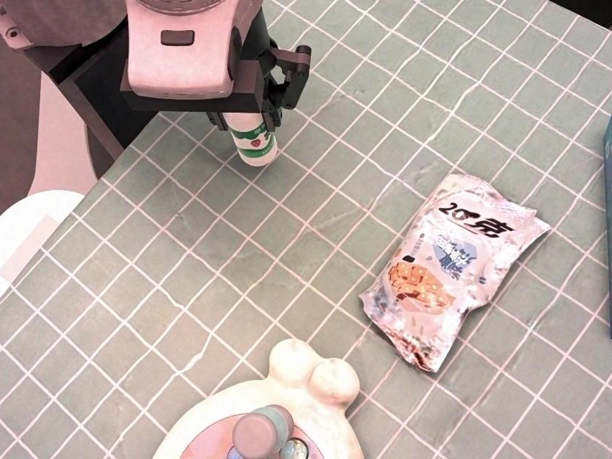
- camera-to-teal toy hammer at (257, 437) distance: 53 centimeters
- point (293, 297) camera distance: 69 centimeters
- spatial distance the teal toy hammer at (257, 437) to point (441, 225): 27 centimeters
